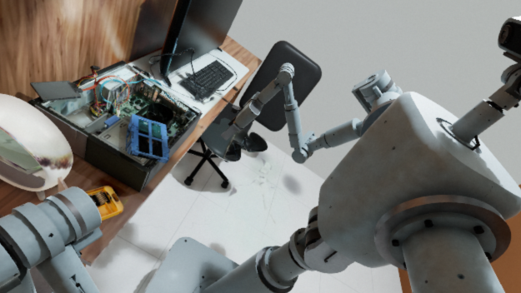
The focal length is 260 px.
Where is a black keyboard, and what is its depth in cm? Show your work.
Location: (217, 70)
Endpoints: (202, 68), (218, 88)
Span in the image = sqrt((218 - 202)^2 + (88 - 68)^2) = 26 px
Real span: about 14.7 cm
Depth = focal length * real span / span in the image = 260 * 14.7 / 26 = 147.0 cm
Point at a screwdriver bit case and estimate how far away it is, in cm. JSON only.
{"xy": [106, 207], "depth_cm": 72.9}
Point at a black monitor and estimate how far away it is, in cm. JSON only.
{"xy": [207, 3], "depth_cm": 111.0}
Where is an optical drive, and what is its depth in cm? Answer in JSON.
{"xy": [109, 134], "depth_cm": 77.0}
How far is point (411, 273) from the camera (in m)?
0.35
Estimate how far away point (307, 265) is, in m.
0.70
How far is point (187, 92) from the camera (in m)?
1.26
